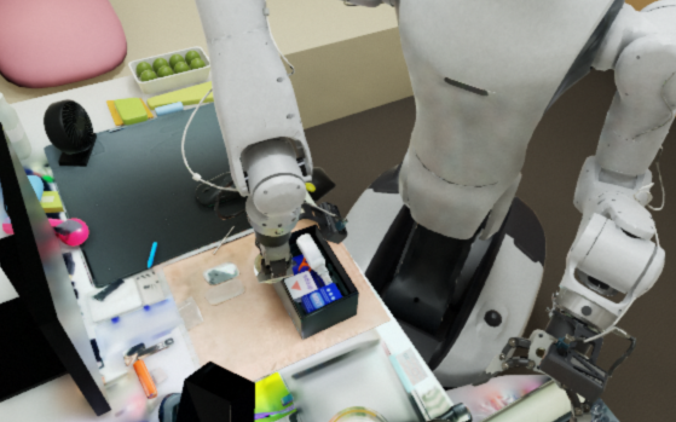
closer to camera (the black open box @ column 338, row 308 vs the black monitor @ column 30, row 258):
black monitor
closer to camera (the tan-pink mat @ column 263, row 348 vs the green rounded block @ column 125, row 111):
tan-pink mat
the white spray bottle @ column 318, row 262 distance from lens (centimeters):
107
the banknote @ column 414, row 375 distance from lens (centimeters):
102
